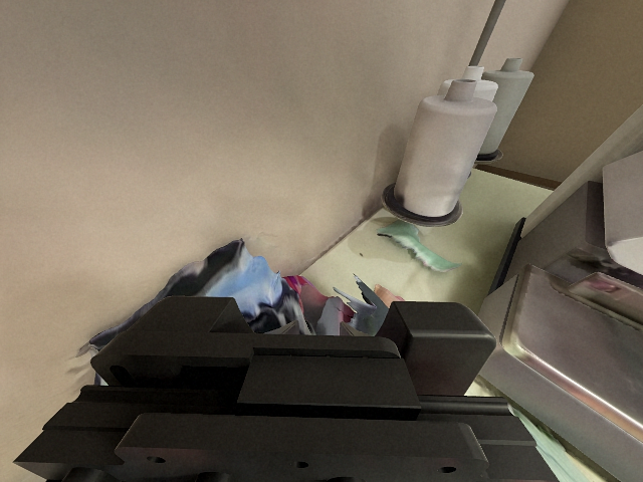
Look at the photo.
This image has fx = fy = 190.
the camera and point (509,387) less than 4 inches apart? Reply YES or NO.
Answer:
NO.
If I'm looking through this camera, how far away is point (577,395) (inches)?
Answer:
Approximately 5.9 inches.
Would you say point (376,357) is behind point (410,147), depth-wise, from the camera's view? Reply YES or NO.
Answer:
NO.
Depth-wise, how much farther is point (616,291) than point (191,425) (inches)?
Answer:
Approximately 5.4 inches.
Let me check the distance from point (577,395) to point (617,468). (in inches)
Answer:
Approximately 3.6 inches.
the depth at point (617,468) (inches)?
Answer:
Approximately 6.4 inches.
